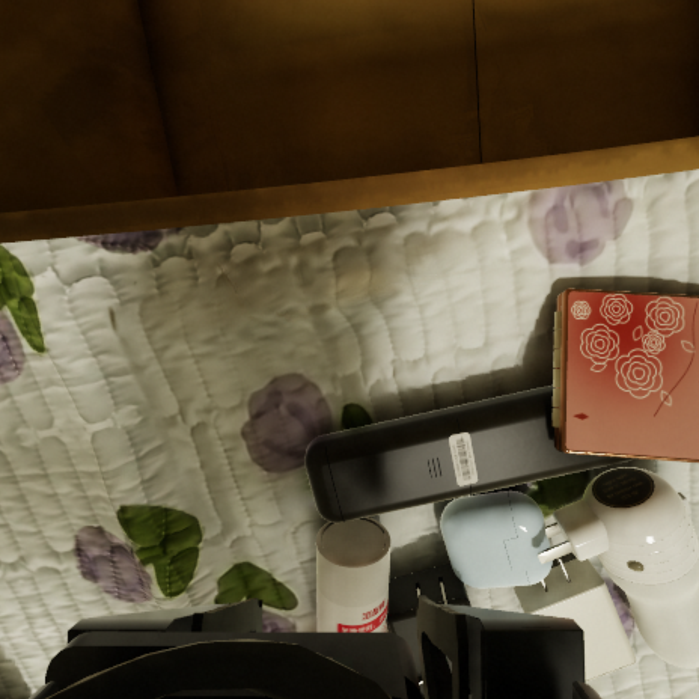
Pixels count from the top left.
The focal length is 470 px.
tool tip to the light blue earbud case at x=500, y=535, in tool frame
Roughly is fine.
Right by 8 centimeters / up by 1 centimeter / forward by 6 centimeters
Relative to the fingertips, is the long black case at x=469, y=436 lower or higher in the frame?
Higher
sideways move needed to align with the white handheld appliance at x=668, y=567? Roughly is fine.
Right by 14 centimeters
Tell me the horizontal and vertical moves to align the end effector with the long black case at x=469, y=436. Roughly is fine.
Right by 5 centimeters / up by 6 centimeters
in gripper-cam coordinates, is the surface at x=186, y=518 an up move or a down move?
Up
